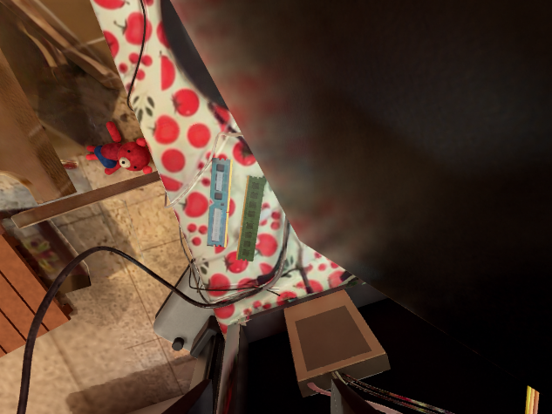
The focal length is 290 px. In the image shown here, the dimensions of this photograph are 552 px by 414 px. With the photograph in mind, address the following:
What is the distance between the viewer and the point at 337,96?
3.20 inches

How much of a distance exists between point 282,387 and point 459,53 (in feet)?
1.324

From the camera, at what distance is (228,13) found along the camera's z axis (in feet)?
0.397

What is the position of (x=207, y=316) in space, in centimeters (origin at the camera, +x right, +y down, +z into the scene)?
(-25.6, 40.9, 107.7)

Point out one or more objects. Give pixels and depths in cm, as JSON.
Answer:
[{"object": "dark cable", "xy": [26, 374], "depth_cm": 30.9}, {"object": "green ram stick", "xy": [248, 235], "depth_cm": 44.0}, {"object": "plush teddy bear", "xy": [131, 152], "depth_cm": 101.9}, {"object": "blue ram stick", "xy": [220, 213], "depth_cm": 42.9}]

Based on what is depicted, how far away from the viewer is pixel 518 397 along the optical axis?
271 millimetres

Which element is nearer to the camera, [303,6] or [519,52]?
[519,52]

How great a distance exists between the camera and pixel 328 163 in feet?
0.363

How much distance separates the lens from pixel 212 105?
1.314ft

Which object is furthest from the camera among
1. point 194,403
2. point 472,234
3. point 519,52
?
point 194,403

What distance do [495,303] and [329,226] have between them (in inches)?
3.47

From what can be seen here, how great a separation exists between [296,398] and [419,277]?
320 mm

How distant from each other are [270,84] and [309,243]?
13.0cm

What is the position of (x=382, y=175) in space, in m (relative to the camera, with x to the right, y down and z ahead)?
(0.030, -0.009, 0.082)

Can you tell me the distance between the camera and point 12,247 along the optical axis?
1106 millimetres

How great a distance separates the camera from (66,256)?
1.172 m

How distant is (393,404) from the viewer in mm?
299

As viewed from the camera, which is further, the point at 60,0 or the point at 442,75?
the point at 60,0
